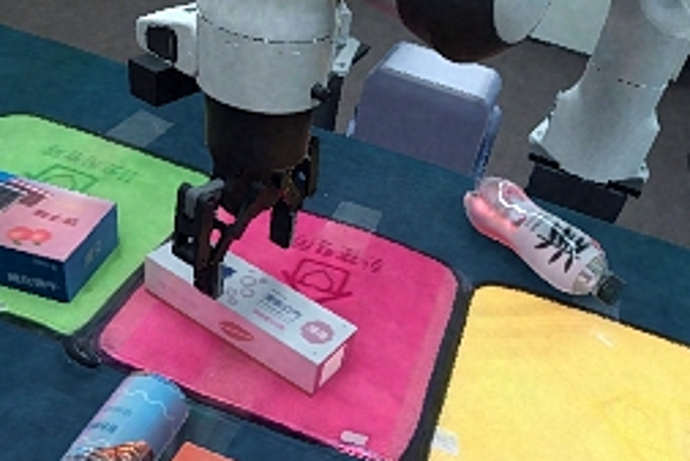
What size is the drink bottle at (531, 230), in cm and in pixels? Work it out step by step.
Actual size: about 18.3 cm
Edges: (474, 188), (601, 283)
Size in pixels = sqrt((601 - 474)^2 + (283 - 188)^2) = 159 px
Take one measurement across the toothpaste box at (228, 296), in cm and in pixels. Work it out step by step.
Actual size: about 19.6 cm
Edges: (154, 250), (342, 368)
Size in pixels = sqrt((342 - 154)^2 + (368 - 250)^2) = 222 px
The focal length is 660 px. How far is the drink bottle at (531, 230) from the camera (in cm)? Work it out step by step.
Depth = focal length * actual size / size in pixels = 660 * 18.3 / 159 = 76.0 cm
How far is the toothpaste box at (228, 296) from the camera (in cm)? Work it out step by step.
Depth = focal length * actual size / size in pixels = 660 * 19.6 / 222 = 58.3 cm
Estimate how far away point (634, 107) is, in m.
0.90
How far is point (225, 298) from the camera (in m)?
0.56
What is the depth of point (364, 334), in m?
0.63
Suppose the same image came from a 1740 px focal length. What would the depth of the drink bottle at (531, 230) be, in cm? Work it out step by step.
Depth = focal length * actual size / size in pixels = 1740 * 18.3 / 159 = 200.3 cm
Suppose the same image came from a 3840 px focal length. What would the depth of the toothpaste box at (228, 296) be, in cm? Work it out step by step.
Depth = focal length * actual size / size in pixels = 3840 * 19.6 / 222 = 339.0 cm
